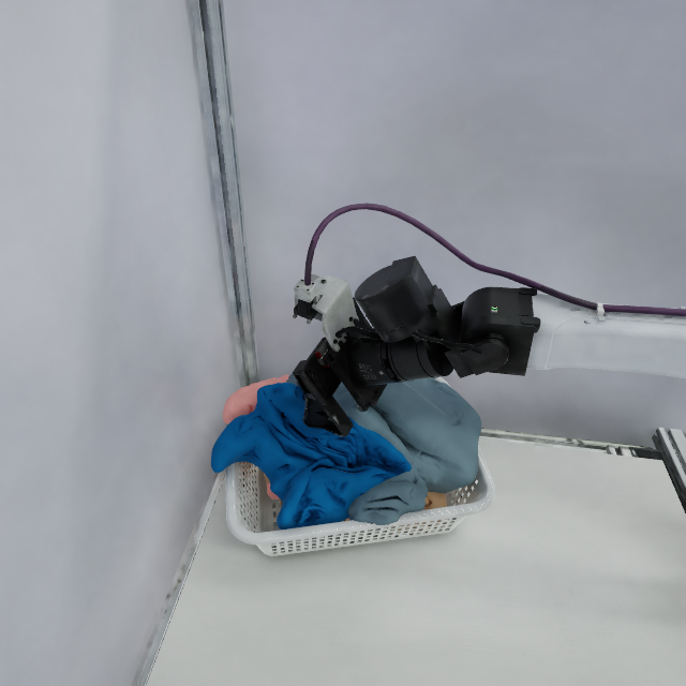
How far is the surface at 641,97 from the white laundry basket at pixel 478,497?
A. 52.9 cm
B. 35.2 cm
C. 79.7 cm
A
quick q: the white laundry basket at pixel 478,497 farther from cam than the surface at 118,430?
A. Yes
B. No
A
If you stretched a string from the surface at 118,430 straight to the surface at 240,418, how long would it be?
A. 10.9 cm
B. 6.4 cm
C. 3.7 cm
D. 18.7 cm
D
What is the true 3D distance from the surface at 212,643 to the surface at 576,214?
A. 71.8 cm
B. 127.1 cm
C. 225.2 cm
A
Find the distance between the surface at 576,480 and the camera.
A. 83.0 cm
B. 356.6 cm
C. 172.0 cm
A
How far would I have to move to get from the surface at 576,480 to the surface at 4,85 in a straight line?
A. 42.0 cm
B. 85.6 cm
B
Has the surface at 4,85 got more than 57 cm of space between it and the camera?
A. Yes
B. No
B
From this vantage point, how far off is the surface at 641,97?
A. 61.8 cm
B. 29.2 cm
A
